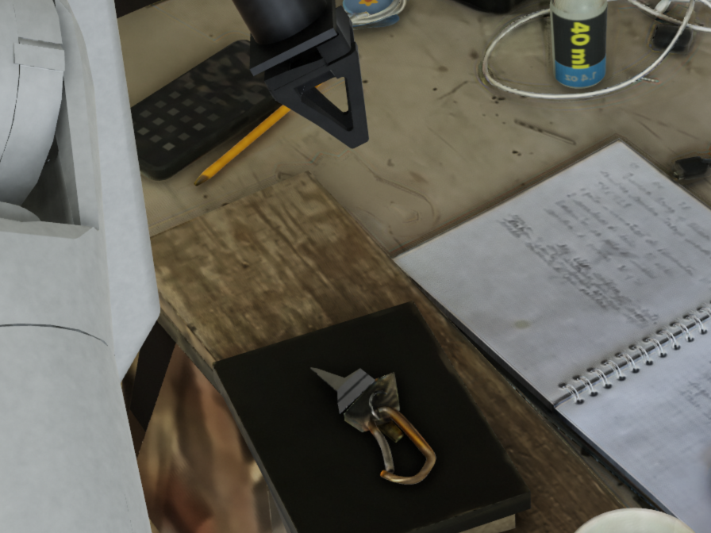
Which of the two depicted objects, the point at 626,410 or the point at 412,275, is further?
the point at 412,275

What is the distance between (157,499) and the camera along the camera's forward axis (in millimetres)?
2333

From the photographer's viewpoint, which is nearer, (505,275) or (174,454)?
(505,275)

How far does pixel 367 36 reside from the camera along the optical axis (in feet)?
6.786

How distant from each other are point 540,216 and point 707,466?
0.281 metres

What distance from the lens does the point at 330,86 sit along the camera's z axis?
2020 millimetres

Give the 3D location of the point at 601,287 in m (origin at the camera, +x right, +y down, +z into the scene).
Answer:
(0.179, 0.015, 1.804)

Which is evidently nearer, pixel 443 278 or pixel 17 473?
pixel 17 473

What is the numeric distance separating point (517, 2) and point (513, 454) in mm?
536

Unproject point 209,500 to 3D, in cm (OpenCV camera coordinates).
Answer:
(-13.4, 21.6, 228.9)

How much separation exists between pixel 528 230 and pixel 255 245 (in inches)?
8.04

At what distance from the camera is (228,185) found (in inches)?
76.15

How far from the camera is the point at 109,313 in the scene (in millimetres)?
976

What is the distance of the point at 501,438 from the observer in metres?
1.688

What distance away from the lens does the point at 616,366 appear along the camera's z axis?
1.732 meters

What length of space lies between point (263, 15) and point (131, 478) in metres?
0.821

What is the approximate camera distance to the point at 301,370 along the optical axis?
5.586 ft
